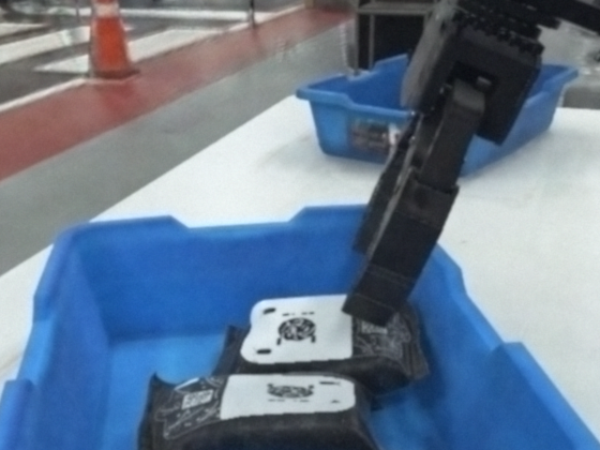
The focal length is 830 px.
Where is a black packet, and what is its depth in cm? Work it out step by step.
Location: (264, 418)
Edge pixels: (139, 423), (372, 427)
Size in pixels = √((372 − 139)² + (427 − 423)²) = 233 px
Actual size ≈ 11.6 cm
Distance from the camera = focal length × actual size / size in pixels = 830 × 11.6 / 233 = 41.3 cm
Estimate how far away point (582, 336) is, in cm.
56.6
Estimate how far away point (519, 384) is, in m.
0.371
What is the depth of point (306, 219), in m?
0.565
